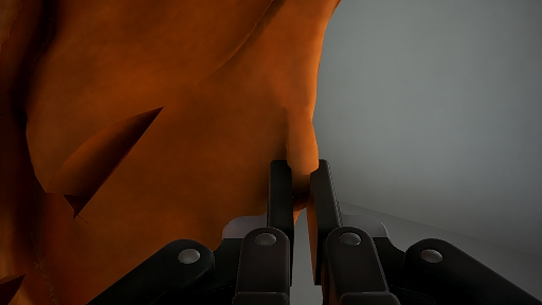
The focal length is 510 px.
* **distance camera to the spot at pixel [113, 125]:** 170mm
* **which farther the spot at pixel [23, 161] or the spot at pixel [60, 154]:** the spot at pixel [23, 161]
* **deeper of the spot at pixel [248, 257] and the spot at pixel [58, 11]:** the spot at pixel [58, 11]
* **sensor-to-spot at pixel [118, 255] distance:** 193mm
